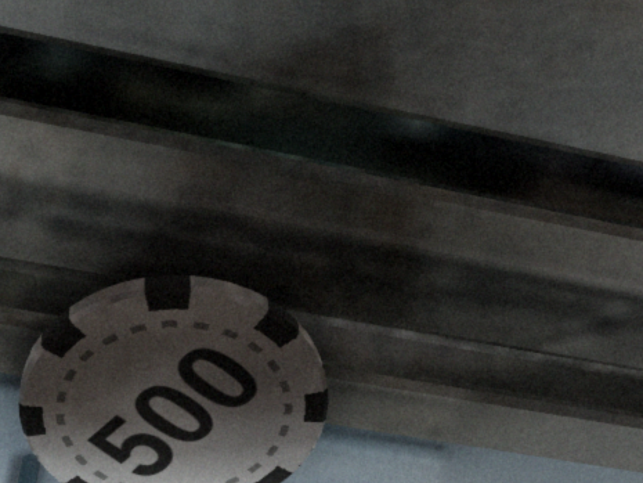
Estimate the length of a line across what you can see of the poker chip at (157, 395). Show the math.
Physical span ≈ 3.9 cm
Edges: (19, 395), (327, 395)
Span in the image = 327 - 19 = 308 px
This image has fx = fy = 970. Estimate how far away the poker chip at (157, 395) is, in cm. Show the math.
Distance from the camera = focal length · physical span / span in the image = 970 · 3.9 / 308 = 12.3 cm
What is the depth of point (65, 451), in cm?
12.6
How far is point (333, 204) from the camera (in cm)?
11.8
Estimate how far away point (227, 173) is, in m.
0.12
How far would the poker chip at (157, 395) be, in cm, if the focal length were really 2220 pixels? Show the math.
Distance from the camera = focal length · physical span / span in the image = 2220 · 3.9 / 308 = 28.1 cm
